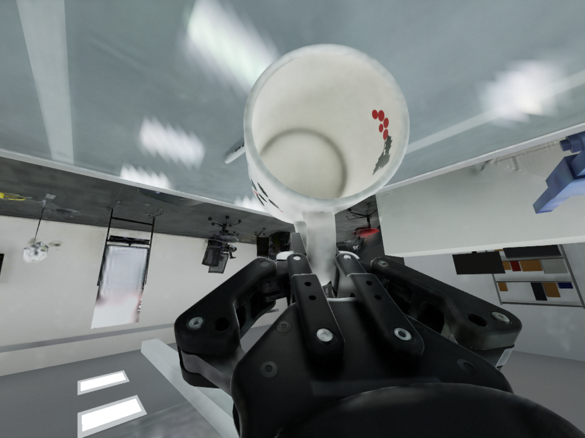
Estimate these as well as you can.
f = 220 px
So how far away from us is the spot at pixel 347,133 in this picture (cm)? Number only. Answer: 18.7
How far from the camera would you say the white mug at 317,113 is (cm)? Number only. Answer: 18.3
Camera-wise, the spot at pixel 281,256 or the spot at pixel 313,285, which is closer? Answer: spot at pixel 313,285
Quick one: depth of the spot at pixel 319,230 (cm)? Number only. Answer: 12.3
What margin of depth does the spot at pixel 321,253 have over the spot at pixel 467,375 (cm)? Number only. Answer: 5.4
